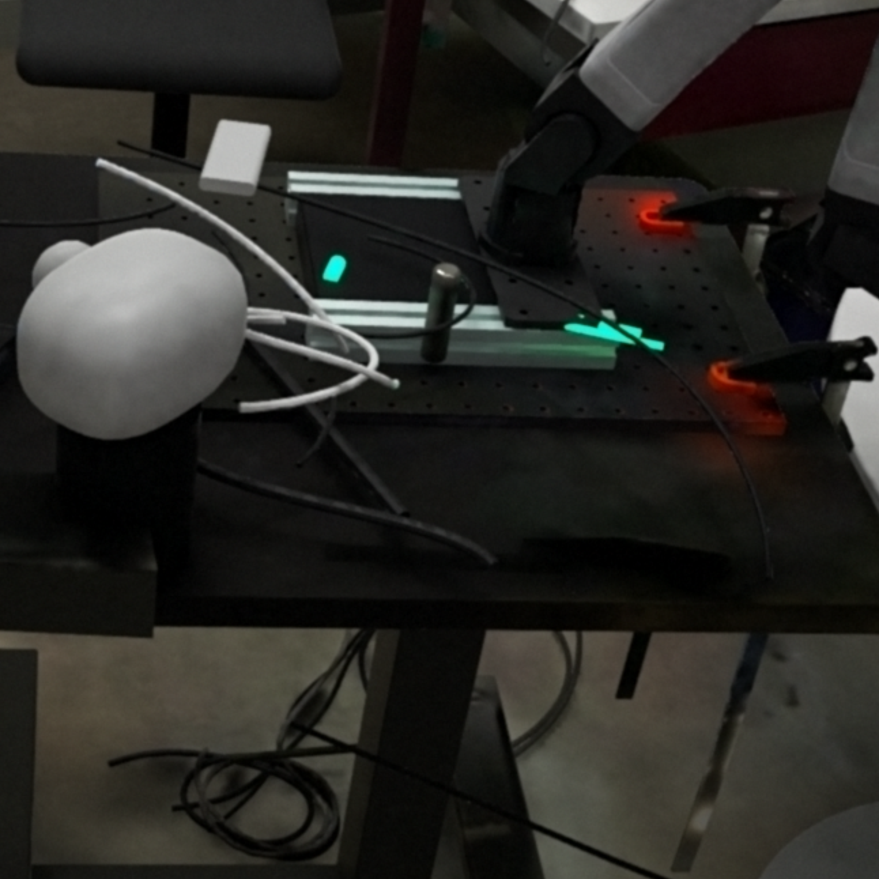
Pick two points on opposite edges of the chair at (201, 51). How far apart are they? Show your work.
True span ≈ 42.0 cm
Endpoints: (17, 40), (340, 60)
Apparent span = √((340 − 17)² + (60 − 40)²) = 324 px
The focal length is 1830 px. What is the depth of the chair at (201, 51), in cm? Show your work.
Depth = focal length × true span / apparent span = 1830 × 42.0 / 324 = 237.2 cm
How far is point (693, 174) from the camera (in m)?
3.153
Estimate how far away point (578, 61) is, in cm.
123.9
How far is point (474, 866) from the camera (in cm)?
179.2
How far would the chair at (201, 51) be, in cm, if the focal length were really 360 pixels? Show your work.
Depth = focal length × true span / apparent span = 360 × 42.0 / 324 = 46.7 cm
